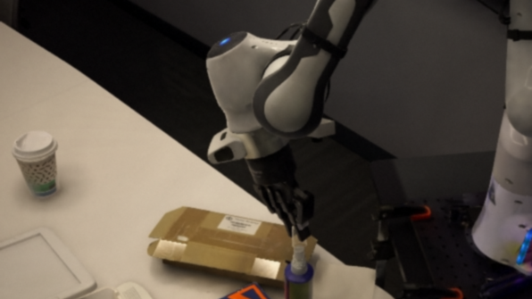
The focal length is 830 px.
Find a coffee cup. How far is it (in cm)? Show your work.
Pixel: (44, 178)
Edges: (23, 177), (57, 172)
Apparent size = sqrt((57 - 23)**2 + (177 - 172)**2) = 34 px
True size ~ 6.8 cm
Distance = focal length * true size / apparent size = 830 * 6.8 / 34 = 166.0 cm
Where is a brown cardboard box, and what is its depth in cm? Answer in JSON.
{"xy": [194, 247], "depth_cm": 156.8}
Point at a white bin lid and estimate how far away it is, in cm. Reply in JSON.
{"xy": [39, 269], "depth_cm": 150.8}
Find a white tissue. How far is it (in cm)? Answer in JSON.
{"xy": [345, 291], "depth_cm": 158.4}
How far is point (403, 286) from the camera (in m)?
1.354
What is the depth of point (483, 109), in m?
2.540
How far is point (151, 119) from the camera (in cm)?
320.3
